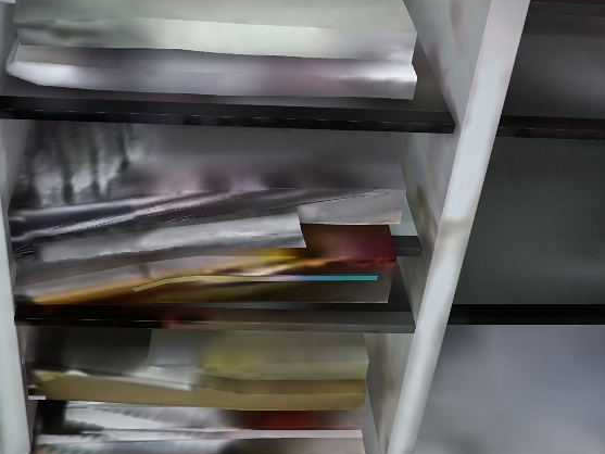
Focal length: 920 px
Comparing the spot at pixel (589, 234) with the spot at pixel (458, 217), the object at greater depth is the spot at pixel (589, 234).
The 3D distance between the spot at pixel (578, 448) and the papers near (102, 357) comes to 33.9 cm.
The camera is separated from the papers near (102, 357) by 56.6 cm.
Looking through the camera, the spot at pixel (210, 389) is about 57.2 cm away.
Looking through the camera, the spot at pixel (276, 160) is about 50.8 cm away.
Taking depth into account, the spot at pixel (479, 279) and the spot at pixel (589, 234) are 10.2 cm apart.
Seen from the camera, the spot at pixel (578, 448) lies at a depth of 65.1 cm.
